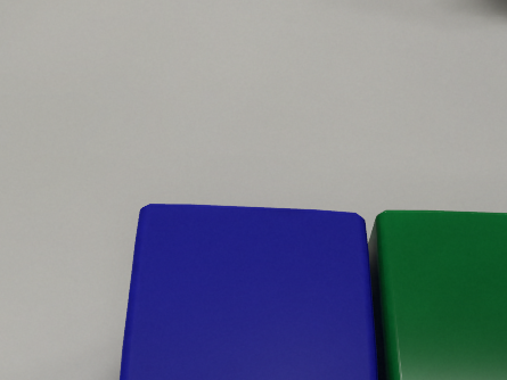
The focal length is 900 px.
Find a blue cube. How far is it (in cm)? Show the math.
Pixel: (279, 370)
Endpoints: (121, 348), (376, 359)
Apparent size = √((376 - 121)² + (359 - 348)²) = 255 px
True size ≈ 5.0 cm
Distance from the camera = focal length · true size / apparent size = 900 · 5.0 / 255 = 17.6 cm
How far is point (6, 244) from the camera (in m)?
0.248
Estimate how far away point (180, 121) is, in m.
0.279
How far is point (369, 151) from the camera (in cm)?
27.6
